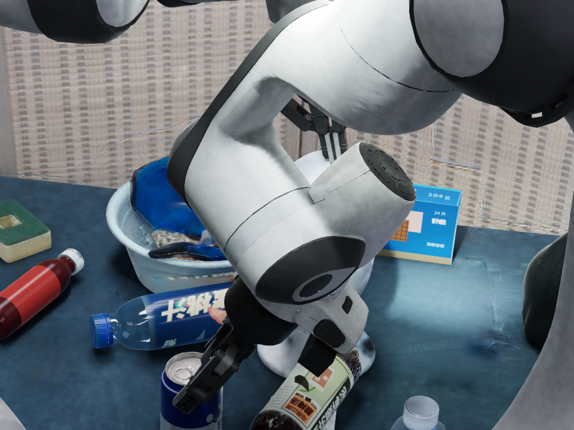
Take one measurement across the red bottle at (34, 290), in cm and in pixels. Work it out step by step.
True size ≈ 4.8 cm
Opposite edges: (22, 275), (47, 305)
Size in the image = √((47 - 22)² + (305 - 275)²) = 39 px
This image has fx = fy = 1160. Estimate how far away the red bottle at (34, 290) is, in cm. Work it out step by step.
Distance = focal length · true size / size in the image = 1160 · 4.8 / 39 = 142.8 cm
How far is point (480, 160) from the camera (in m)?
1.773
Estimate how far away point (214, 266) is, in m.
1.411
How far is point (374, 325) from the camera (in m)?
1.478
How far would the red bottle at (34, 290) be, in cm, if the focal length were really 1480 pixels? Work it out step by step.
Distance = focal length · true size / size in the image = 1480 · 4.8 / 39 = 182.2 cm
